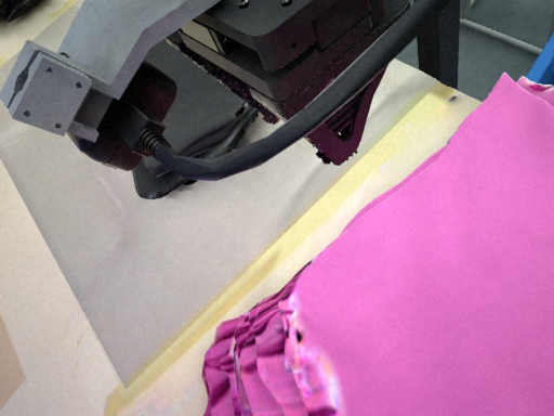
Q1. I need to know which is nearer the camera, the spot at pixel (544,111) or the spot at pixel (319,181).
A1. spot at pixel (544,111)

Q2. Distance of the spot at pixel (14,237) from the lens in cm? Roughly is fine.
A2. 46

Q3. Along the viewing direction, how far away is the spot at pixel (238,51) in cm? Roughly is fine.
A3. 16

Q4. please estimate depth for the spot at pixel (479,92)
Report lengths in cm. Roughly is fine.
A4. 121

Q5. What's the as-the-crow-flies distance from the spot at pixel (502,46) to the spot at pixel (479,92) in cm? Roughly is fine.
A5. 17

